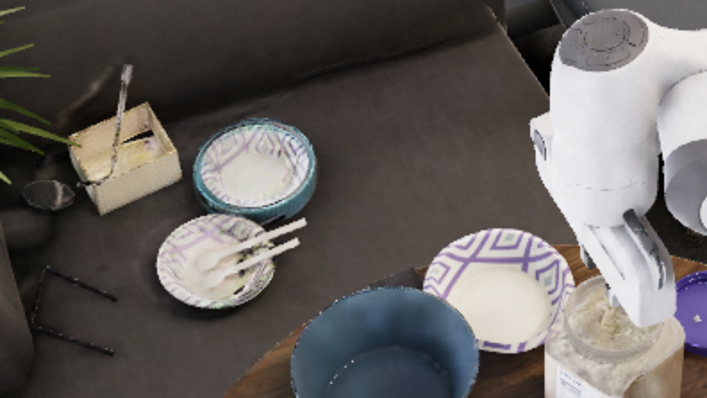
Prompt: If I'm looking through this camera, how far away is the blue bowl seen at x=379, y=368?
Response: 178 cm

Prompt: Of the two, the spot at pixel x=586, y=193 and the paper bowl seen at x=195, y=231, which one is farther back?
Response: the paper bowl seen at x=195, y=231

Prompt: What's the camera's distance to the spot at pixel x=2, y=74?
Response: 254 cm

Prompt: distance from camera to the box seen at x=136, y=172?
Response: 277 cm

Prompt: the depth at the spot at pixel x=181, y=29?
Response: 281 cm

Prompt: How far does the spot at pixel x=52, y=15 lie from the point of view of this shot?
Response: 270 cm

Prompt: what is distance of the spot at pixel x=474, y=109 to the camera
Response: 288 cm

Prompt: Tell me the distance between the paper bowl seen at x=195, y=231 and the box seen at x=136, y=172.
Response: 14 cm

